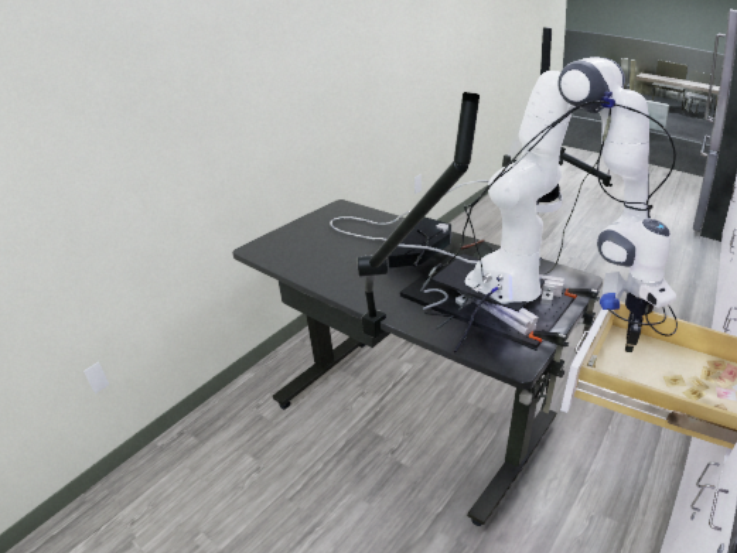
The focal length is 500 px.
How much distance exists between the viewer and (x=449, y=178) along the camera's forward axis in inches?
25.02

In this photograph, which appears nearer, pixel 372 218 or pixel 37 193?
pixel 37 193

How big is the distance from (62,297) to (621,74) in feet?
5.97

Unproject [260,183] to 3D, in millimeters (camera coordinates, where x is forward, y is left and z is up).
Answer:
(2138, 474, 402)

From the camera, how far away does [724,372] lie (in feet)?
3.62

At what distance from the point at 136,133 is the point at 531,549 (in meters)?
1.97

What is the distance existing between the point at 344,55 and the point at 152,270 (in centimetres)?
134.3

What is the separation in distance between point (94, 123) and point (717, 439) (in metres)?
2.02

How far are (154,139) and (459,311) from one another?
3.992 feet

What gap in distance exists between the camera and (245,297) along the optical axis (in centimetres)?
226.2

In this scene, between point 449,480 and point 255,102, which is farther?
point 255,102

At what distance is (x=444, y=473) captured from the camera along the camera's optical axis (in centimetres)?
180.2

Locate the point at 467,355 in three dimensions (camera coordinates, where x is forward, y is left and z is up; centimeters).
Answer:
(126.1, -25.2, -20.5)

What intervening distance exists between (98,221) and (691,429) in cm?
188.4

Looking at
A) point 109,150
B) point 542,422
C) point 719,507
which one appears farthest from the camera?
point 542,422

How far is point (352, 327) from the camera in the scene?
1.60m

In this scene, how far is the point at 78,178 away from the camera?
147.1 cm

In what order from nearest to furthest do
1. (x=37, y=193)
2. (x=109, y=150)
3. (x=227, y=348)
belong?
(x=37, y=193) → (x=109, y=150) → (x=227, y=348)

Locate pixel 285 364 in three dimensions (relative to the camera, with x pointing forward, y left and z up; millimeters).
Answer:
(2415, 412, -427)

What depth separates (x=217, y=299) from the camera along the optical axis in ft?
6.98

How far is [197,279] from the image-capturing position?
201.1cm

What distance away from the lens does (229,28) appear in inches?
68.47

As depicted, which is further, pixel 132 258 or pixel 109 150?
pixel 132 258
